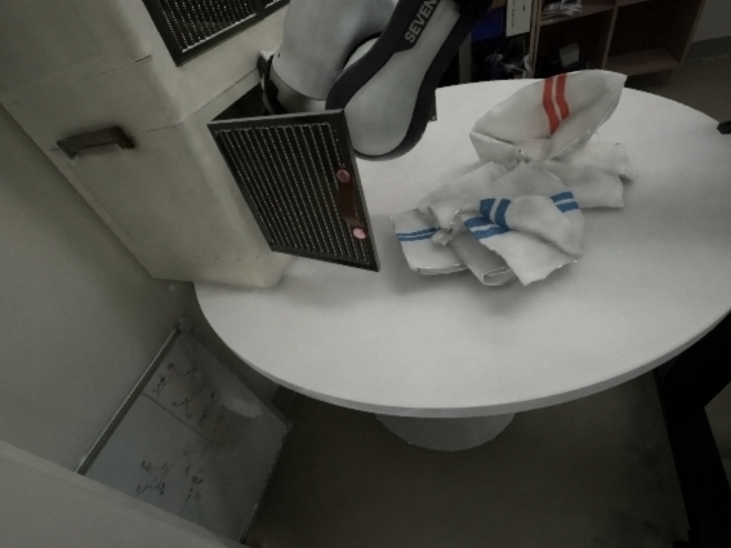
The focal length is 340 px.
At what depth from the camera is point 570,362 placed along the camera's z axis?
0.370 m

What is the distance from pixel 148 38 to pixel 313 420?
1.102 metres

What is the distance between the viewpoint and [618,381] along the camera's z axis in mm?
365

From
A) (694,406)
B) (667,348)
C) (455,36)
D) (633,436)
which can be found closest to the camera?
(455,36)

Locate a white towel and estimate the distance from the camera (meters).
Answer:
(549, 114), 0.550 meters

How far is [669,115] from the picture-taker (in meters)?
0.646

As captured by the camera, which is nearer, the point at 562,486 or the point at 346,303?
the point at 346,303

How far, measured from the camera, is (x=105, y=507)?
30.6cm

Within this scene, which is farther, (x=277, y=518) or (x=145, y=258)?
(x=277, y=518)

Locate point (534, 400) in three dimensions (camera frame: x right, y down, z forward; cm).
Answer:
(15.5, 12.1, 35.3)

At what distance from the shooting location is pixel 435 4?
26.8 centimetres

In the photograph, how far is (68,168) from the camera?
1.478ft

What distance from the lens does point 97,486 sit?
0.315 meters

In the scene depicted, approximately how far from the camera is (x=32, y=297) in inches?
17.92

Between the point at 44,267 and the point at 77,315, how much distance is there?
0.313 feet

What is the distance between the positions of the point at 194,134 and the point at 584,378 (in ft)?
1.560

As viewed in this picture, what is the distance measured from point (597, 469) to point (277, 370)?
3.035ft

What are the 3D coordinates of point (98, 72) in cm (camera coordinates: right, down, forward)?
(-28.2, -21.1, 32.2)
